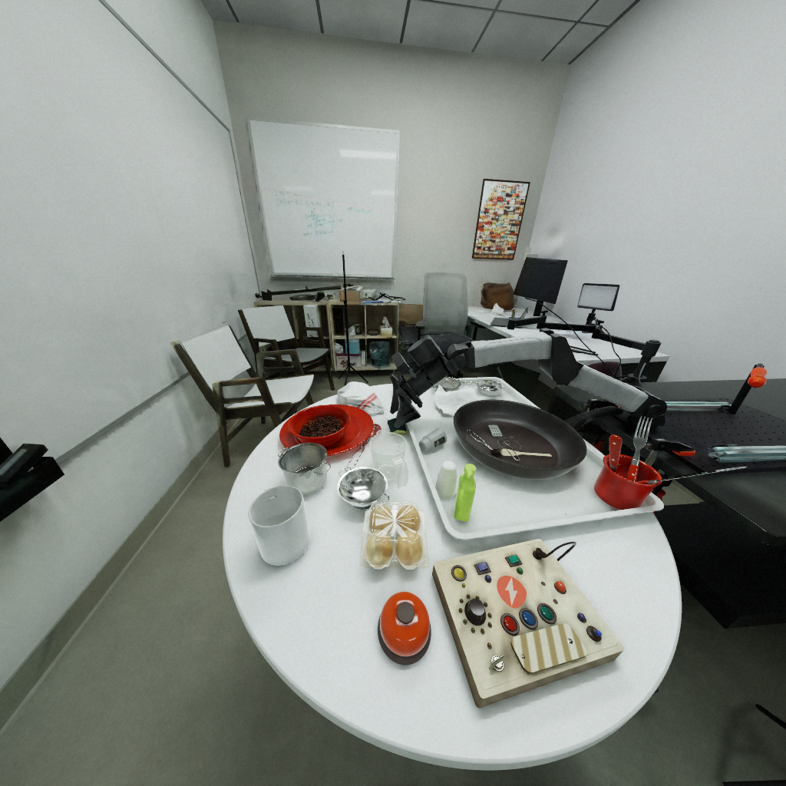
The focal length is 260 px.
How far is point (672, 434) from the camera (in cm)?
68.2
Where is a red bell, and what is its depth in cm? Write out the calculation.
Location: (407, 633)
Endpoints: (377, 628), (431, 628)
Apparent size = 431 - 377 = 54 px
Actual size: about 7.1 cm
Distance = focal length * actual size / apparent size = 260 * 7.1 / 54 = 34.2 cm
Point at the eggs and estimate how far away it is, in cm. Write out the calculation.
Location: (388, 535)
Endpoints: (362, 535), (426, 535)
Apparent size = 426 - 362 = 64 px
Actual size: about 10.8 cm
Distance = focal length * actual size / apparent size = 260 * 10.8 / 64 = 43.9 cm
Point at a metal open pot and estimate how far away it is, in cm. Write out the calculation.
Location: (307, 469)
Endpoints: (298, 444), (312, 492)
Apparent size = sqrt((312 - 298)^2 + (492 - 444)^2) = 50 px
Actual size: about 11.2 cm
Distance = focal length * actual size / apparent size = 260 * 11.2 / 50 = 58.2 cm
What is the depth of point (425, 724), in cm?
28.1
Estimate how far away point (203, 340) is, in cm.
148.2
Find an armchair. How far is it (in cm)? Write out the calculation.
Location: (226, 355)
Endpoints: (207, 401), (299, 360)
Apparent size = sqrt((299 - 207)^2 + (401 - 360)^2) = 101 px
Actual size: about 59.5 cm
Distance = focal length * actual size / apparent size = 260 * 59.5 / 101 = 153.2 cm
